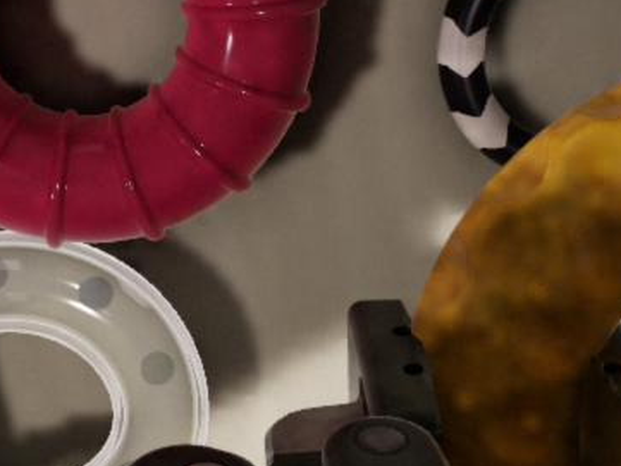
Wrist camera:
How far does the camera sit from the surface at (547, 134) in centimeters? Round it. Reply in plain English.
Answer:
The photo places the surface at (547, 134) at a depth of 15 cm.
Identify the one closer to the camera: the surface at (274, 121) or the surface at (515, 446). Reply in plain English.
Answer:
Of the surface at (274, 121) and the surface at (515, 446), the lower depth value goes to the surface at (515, 446).
please estimate depth for the surface at (592, 389)
(in centimeters) Round it. Reply in plain English.
Answer:
Relative to the camera, the surface at (592, 389) sits at a depth of 15 cm.
Need depth of the surface at (534, 251) from the camera. (in centimeters) Round it. Reply in plain English.
Answer:
The camera sees the surface at (534, 251) at a depth of 15 cm.
What's the distance between the surface at (277, 31) and the surface at (515, 446) in centimeters? Round it. Reply in plain English.
Answer:
Taking depth into account, the surface at (277, 31) and the surface at (515, 446) are 11 cm apart.
Give the 3D distance separating the surface at (7, 119) and the surface at (547, 134). (in centimeters) Round it. Reply in plain English.
Answer:
Between the surface at (7, 119) and the surface at (547, 134), the distance is 12 cm.
